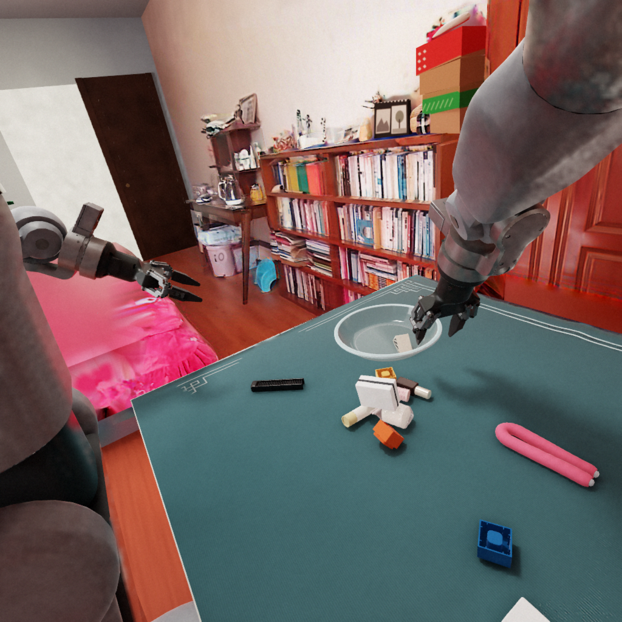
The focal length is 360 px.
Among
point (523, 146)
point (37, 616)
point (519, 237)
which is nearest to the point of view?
point (523, 146)

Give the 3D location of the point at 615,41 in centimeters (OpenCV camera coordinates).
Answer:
(12.1, -10.7, 14.5)

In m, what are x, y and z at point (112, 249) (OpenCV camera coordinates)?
(-0.358, -0.110, 0.656)

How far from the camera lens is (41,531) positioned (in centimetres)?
25.9

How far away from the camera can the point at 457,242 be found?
1.487ft

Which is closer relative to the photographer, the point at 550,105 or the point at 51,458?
the point at 550,105

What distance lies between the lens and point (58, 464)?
320 mm

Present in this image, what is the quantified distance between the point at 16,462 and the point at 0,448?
0.058 feet

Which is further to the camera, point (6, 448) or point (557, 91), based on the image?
point (6, 448)

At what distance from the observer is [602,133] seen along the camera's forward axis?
202 mm

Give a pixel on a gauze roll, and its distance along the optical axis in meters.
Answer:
(397, 418), 0.564 meters

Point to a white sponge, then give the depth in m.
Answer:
(367, 394), 0.574 m

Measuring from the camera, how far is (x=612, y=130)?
8.08 inches

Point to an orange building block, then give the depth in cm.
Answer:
[386,435], 53.0 cm

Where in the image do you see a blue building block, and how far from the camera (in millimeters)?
[495,536], 391 millimeters

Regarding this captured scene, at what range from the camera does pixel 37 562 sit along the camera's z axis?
0.252 meters

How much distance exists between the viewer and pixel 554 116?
192mm

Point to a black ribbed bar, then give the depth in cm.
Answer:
(292, 382), 71.2 cm

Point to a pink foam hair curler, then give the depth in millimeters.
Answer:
[540,450], 485 millimeters

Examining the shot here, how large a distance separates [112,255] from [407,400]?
1.912 feet

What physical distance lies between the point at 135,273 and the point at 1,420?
449 millimetres

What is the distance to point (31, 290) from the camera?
0.330 m

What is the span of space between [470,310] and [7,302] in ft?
1.918
